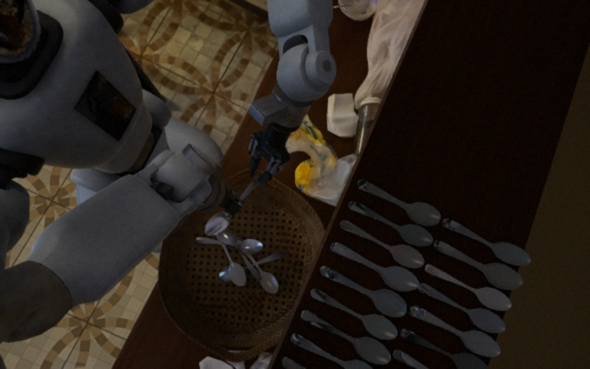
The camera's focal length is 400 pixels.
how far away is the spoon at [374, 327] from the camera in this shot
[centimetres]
Close to 84 centimetres.
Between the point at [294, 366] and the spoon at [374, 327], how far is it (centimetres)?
I'd say 18 centimetres.
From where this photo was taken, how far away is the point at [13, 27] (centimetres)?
Roughly 44 centimetres from the viewpoint.
